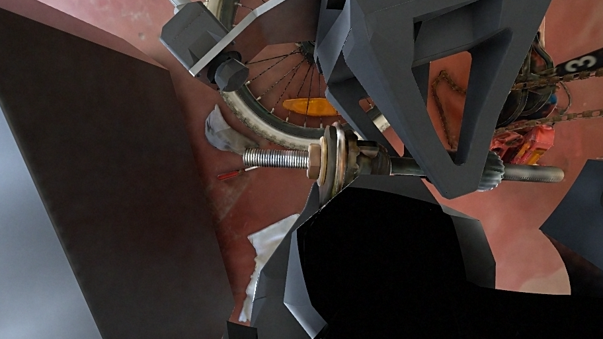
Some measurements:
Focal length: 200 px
To be in line with the dirty rag at pixel (213, 129), the fingertips should slide one hundred eighty-four millimetres to the left.
Right now, the rusty bike chain at pixel (570, 116) is three hundred forty-six millimetres from the gripper tips.
Along where the gripper points, the separation between its tips and the dirty rag at pixel (213, 129) is two hundred nineteen millimetres.
